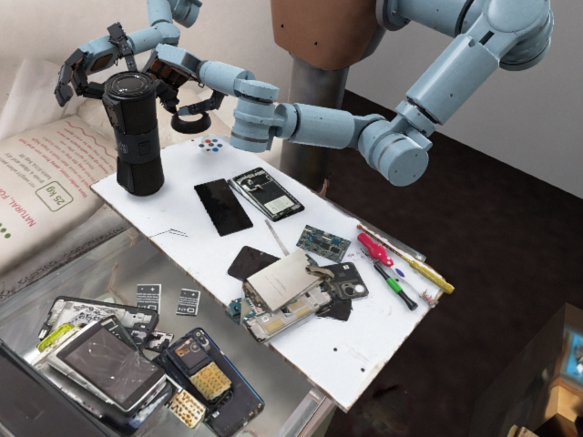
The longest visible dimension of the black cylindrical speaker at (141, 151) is 9.5 inches.
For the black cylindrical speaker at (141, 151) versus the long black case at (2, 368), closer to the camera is the long black case.
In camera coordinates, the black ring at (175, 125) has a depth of 38.6 inches.
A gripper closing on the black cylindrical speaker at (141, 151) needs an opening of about 3.1 inches.
